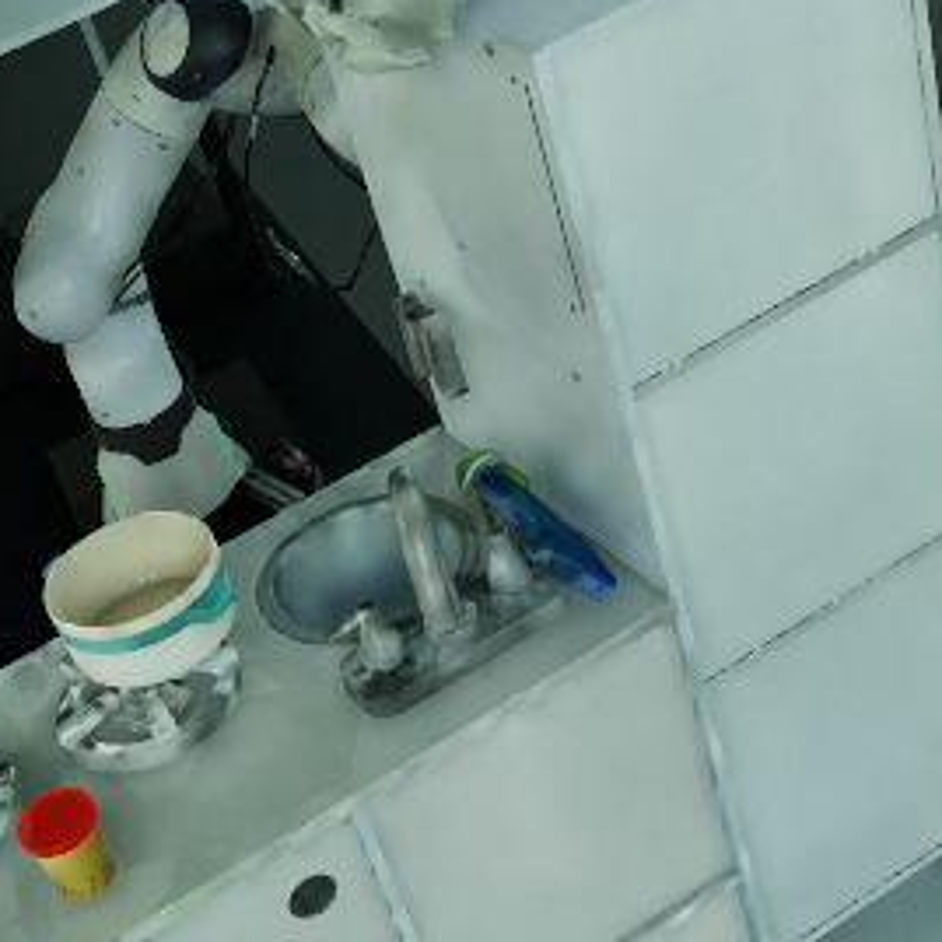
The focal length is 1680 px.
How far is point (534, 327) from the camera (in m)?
1.057
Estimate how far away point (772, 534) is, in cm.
110.1
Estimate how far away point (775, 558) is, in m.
1.112
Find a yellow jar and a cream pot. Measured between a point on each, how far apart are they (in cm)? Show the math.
Yellow jar: at (92, 880), depth: about 101.4 cm
Cream pot: at (159, 572), depth: about 122.0 cm
Gap across the image: about 17.2 cm
Depth gap = 122.0 - 101.4 = 20.6 cm
Distance = sqrt(gap across the image^2 + depth gap^2) = sqrt(17.2^2 + 20.6^2) = 26.8 cm
